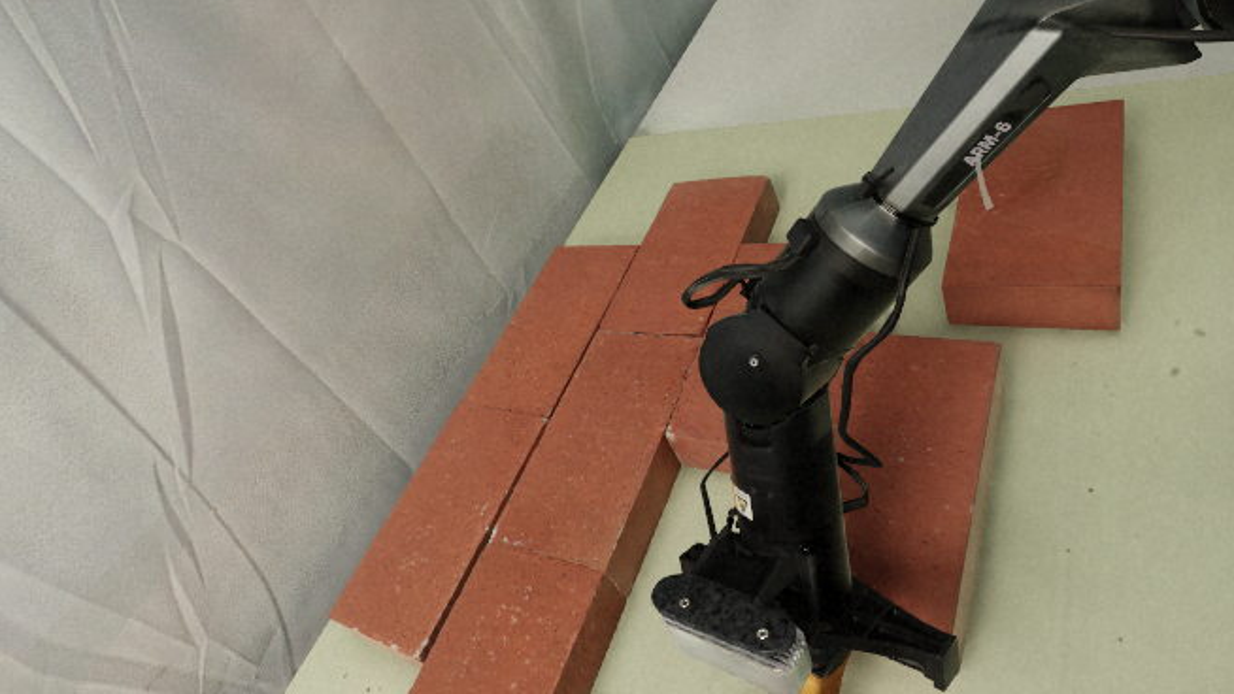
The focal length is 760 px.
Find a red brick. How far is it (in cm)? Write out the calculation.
Pixel: (483, 453)
Opposite edges: (373, 644), (498, 408)
Size in pixels = √((498 − 373)² + (644 − 408)²) = 267 px
True size ≈ 23.8 cm
Distance from the camera = focal length × true size ÷ size in pixels = 760 × 23.8 ÷ 267 = 67.7 cm
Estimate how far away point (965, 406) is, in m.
0.547
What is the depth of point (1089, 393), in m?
0.563
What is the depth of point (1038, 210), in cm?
63.9
